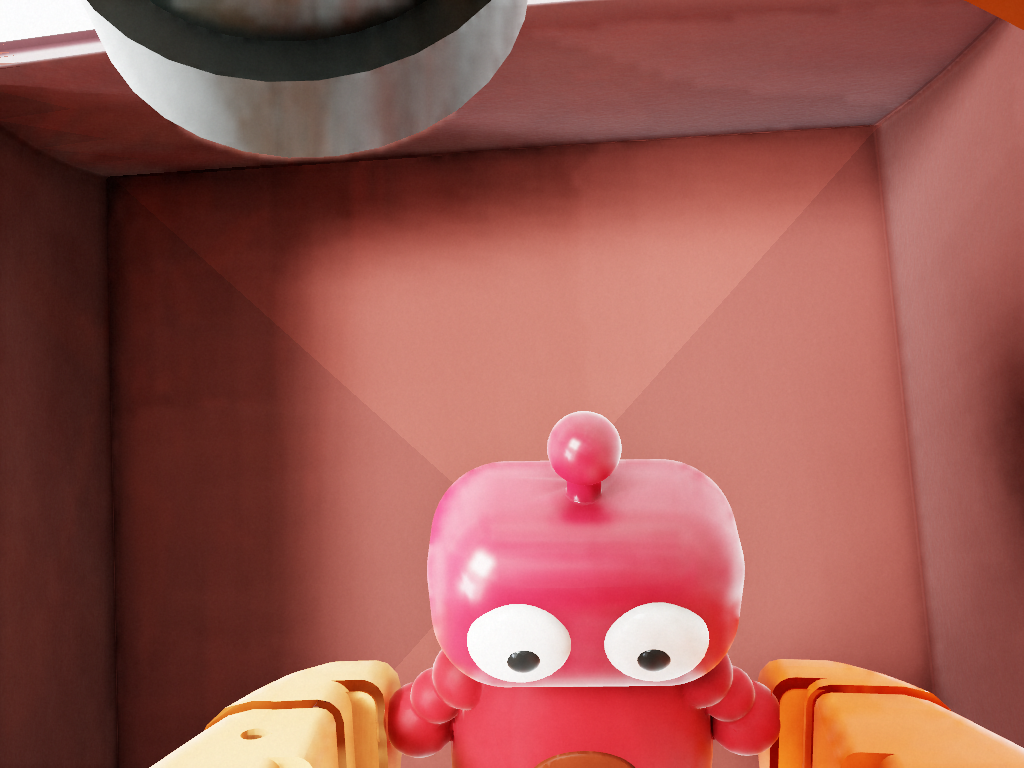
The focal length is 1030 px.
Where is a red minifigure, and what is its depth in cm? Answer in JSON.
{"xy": [526, 590], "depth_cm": 5.2}
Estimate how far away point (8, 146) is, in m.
0.12
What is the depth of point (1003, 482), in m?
0.12
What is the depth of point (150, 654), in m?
0.15
